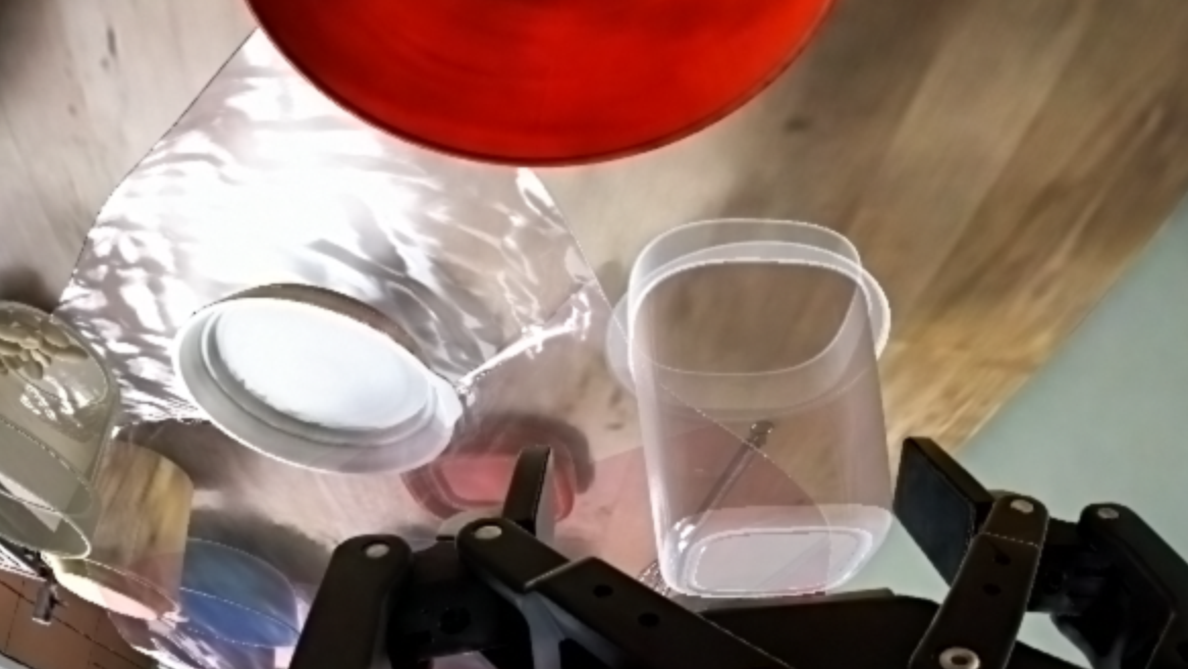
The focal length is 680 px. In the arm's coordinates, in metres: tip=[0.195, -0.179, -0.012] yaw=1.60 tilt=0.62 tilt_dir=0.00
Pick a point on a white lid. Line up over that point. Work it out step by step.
White lid: pixel (231, 364)
Spot straight below the gripper: (709, 327)
Gap right in the picture: about -0.159 m
Gap up in the picture: about -0.011 m
Picture right, in the arm's axes = (cos(yaw), sin(yaw)) = (cos(1.60), sin(1.60)) = (-0.029, 1.000)
Picture up, in the arm's axes = (-sin(yaw), cos(yaw)) = (-1.000, -0.029)
Move = gap right * picture right + gap up * picture up = -0.159 * (-0.029, 1.000) + (-0.011) * (-1.000, -0.029) = (0.016, -0.159) m
Goal = tip + move = (0.195, -0.179) + (0.016, -0.159) = (0.211, -0.338) m
Distance to move = sqrt(0.016^2 + (-0.159)^2) = 0.160 m
Already lined up (within 0.02 m)? 0.160 >= 0.02, so no
